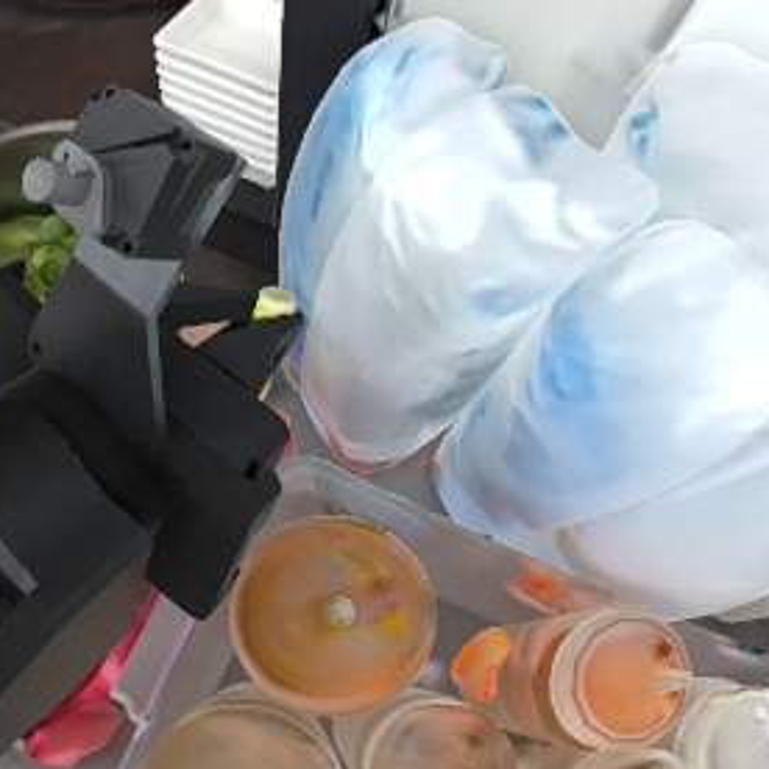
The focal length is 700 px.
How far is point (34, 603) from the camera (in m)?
0.114
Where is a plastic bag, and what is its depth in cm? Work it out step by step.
Location: (608, 424)
Edges: (543, 313), (676, 484)
Apparent span = sqrt((676 - 543)^2 + (484 - 313)^2) = 217 px
Physical span ≈ 6.4 cm
Depth = focal length * physical span / apparent span = 700 * 6.4 / 217 = 20.6 cm
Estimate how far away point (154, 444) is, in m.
0.152
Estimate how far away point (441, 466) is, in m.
0.350
